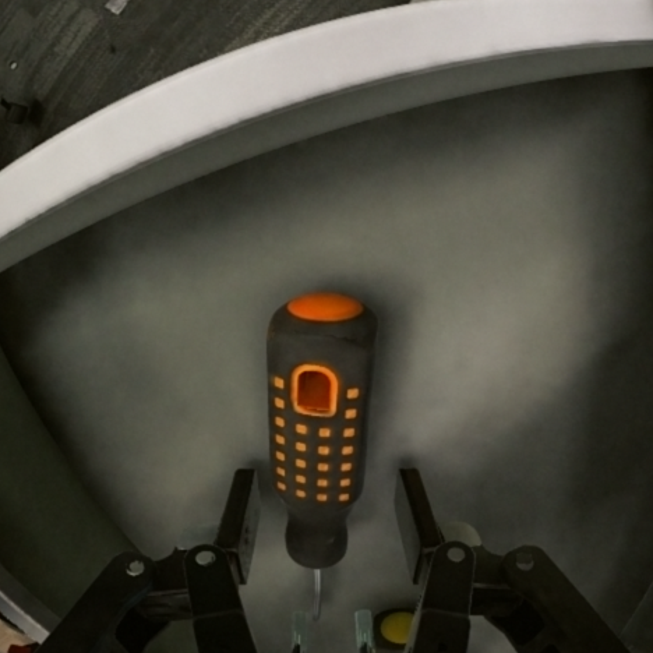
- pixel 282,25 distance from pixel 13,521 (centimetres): 82.4
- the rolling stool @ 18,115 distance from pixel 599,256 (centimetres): 97.3
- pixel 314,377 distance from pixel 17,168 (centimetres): 9.0
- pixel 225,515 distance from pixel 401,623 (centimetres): 14.1
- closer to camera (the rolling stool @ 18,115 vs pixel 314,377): pixel 314,377
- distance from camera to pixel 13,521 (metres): 0.097
